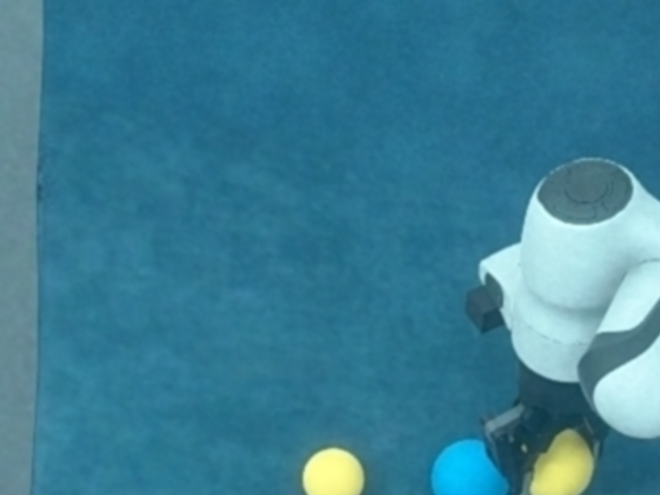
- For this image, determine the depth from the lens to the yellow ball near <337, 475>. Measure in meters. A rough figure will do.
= 4.2
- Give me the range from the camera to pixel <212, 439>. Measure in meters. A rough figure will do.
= 4.3
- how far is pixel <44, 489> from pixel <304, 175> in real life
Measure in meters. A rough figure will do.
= 0.4
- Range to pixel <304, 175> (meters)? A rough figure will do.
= 4.4
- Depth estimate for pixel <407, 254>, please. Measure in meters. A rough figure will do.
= 4.4
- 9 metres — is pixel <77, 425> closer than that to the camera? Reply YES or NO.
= YES
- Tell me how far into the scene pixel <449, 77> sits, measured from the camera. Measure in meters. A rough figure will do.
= 4.5
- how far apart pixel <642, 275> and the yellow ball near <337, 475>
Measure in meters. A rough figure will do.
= 0.4
